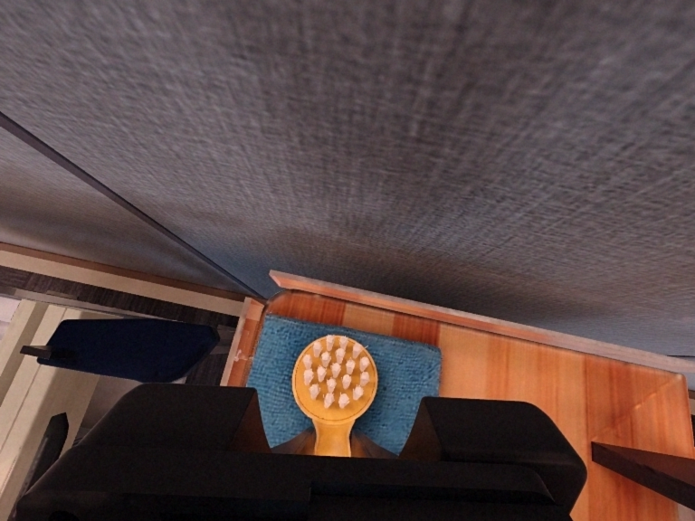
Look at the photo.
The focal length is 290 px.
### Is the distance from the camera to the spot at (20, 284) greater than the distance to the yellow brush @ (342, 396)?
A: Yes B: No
A

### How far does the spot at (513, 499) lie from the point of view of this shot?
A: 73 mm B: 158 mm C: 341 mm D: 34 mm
D

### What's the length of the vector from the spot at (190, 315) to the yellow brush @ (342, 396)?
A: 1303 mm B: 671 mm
B

